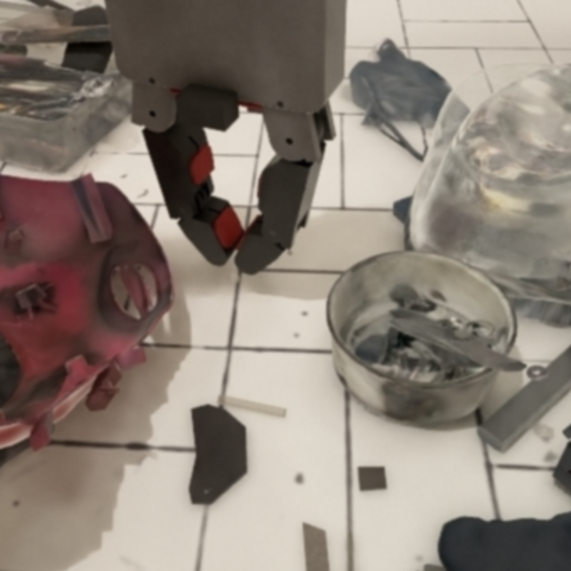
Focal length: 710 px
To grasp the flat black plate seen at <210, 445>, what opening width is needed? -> 0.037m
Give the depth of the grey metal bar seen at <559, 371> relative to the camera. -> 0.559m
